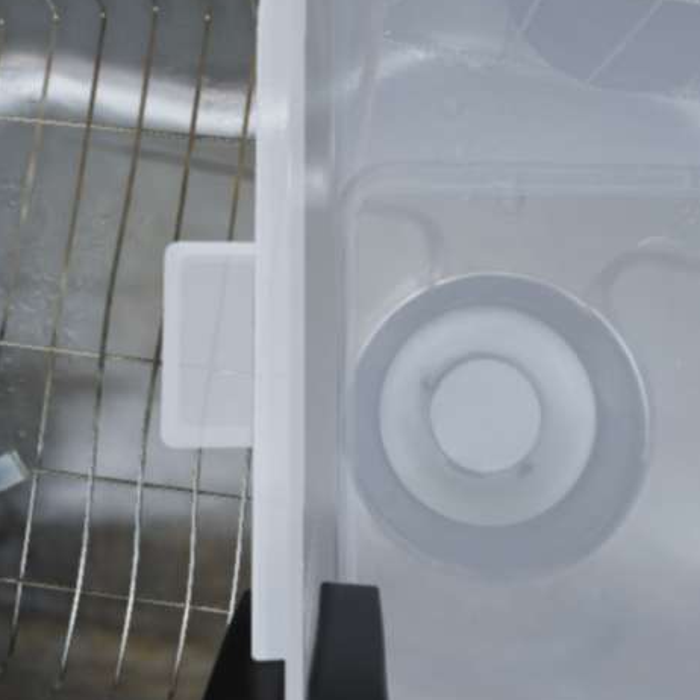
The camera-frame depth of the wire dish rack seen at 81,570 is 0.269m.
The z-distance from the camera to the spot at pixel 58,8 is 0.310m.
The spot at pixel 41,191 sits 0.358m from the camera.
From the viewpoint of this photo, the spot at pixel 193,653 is 0.335m away.
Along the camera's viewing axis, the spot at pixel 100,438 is 0.351m out.
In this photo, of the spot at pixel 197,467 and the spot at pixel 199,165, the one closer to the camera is the spot at pixel 197,467.
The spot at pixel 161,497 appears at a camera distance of 0.350m.
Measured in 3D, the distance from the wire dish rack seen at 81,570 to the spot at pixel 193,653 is 0.104m.
